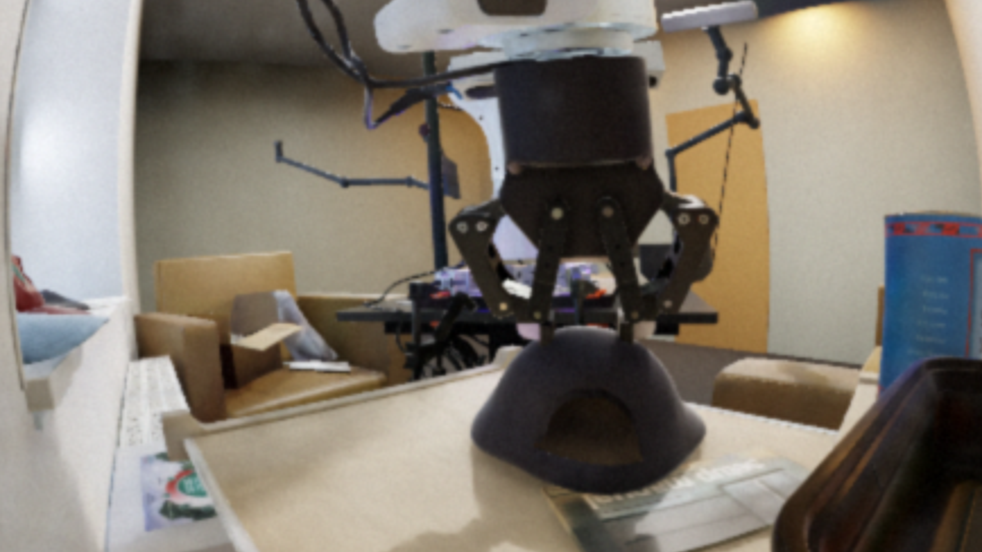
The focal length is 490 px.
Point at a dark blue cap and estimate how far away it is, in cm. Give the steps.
Location: (598, 363)
Edge pixels: (560, 486), (631, 343)
Span in the image = sqrt((631 - 560)^2 + (486 - 343)^2) = 160 px
Physical span ≈ 8.4 cm
Distance = focal length * physical span / span in the image = 490 * 8.4 / 160 = 25.7 cm
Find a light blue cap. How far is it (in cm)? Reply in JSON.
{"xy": [46, 331], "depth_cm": 25.1}
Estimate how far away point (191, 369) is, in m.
1.18
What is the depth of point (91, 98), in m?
1.15
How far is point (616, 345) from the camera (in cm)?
24.5
